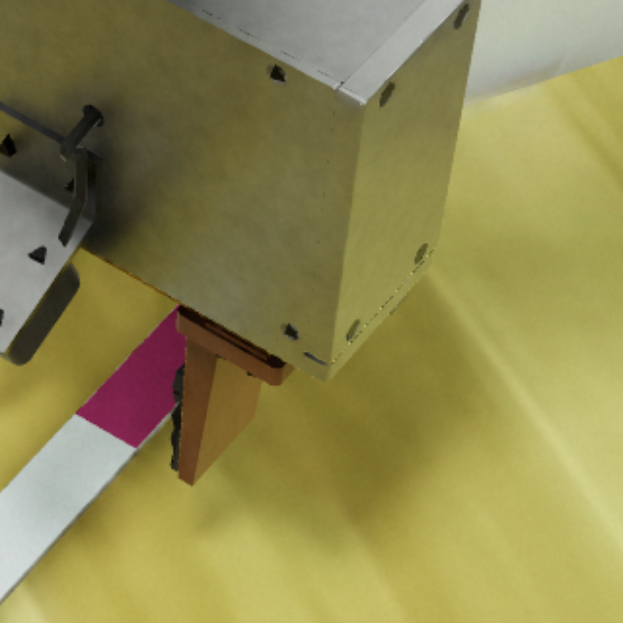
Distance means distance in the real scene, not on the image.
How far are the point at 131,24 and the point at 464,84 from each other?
0.069 m

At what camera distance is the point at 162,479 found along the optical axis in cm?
63.4

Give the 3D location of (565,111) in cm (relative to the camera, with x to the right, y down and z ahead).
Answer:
(7.5, -5.9, 73.4)

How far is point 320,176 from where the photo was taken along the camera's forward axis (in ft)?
1.558

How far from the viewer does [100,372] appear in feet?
2.150

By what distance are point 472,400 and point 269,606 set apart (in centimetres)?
8.7

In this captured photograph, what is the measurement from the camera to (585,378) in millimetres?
668

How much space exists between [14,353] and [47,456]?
10.9 cm

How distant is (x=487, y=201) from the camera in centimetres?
70.8

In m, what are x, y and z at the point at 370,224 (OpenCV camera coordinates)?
(0.012, -0.017, 0.491)

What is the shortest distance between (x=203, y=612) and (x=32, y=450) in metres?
0.065

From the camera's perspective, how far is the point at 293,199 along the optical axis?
484mm

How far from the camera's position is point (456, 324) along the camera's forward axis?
2.220 ft

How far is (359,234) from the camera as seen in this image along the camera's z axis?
19.21 inches

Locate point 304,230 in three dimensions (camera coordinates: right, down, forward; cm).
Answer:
(-0.1, -1.6, 48.8)

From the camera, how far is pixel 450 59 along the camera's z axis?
48.4 centimetres
